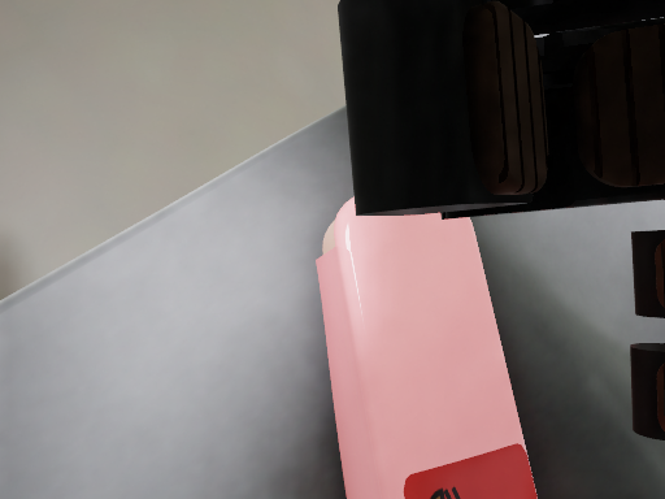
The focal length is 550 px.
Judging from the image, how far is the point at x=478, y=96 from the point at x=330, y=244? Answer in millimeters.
about 92 millimeters
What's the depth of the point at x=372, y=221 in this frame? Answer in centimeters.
about 13 centimeters
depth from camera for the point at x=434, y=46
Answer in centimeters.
about 5 centimeters
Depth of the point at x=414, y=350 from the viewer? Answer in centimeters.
about 13 centimeters
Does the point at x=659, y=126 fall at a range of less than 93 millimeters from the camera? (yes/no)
yes
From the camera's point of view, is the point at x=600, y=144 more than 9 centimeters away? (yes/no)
no
